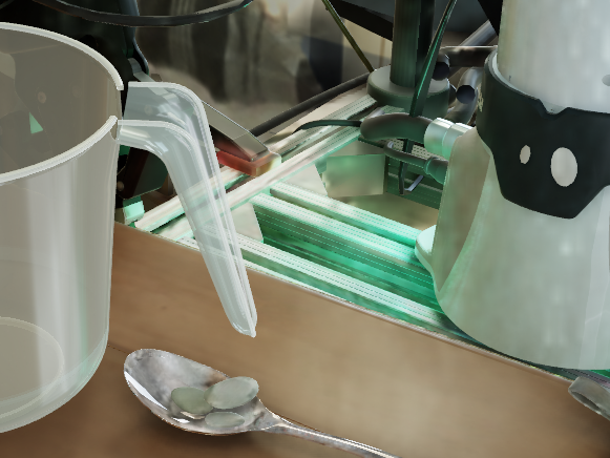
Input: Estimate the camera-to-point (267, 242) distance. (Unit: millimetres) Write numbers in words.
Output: Eight hundred forty-one millimetres
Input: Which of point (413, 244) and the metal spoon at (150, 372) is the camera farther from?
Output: Point (413, 244)
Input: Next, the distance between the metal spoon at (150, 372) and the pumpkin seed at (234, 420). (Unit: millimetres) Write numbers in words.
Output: Forty-one millimetres
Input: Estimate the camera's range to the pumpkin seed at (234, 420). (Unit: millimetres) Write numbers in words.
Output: Four hundred eighty-one millimetres
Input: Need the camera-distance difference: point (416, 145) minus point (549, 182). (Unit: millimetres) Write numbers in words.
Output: Two hundred seventy-six millimetres
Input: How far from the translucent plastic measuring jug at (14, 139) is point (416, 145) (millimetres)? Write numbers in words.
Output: Four hundred thirty-five millimetres
